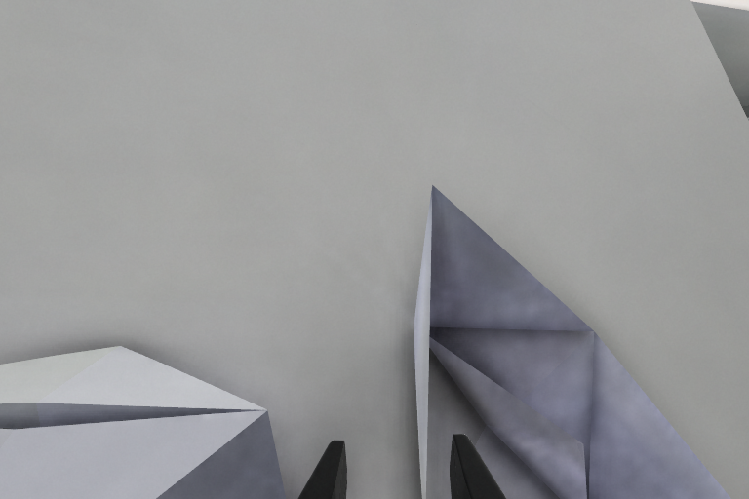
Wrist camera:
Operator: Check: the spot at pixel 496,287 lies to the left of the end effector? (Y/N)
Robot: N
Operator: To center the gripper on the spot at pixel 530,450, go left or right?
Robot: Right for the spot at pixel 530,450.
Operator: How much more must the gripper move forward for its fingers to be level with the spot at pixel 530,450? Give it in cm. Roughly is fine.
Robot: Approximately 3 centimeters.
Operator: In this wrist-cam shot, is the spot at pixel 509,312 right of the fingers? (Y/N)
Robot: Y
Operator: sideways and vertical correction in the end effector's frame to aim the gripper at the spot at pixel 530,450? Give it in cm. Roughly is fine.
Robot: Move 5 centimeters right and 4 centimeters down.
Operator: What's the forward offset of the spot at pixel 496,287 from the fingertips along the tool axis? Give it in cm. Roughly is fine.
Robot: Estimated 6 centimeters.
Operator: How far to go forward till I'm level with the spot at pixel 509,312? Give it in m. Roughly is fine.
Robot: Close to 0.07 meters.
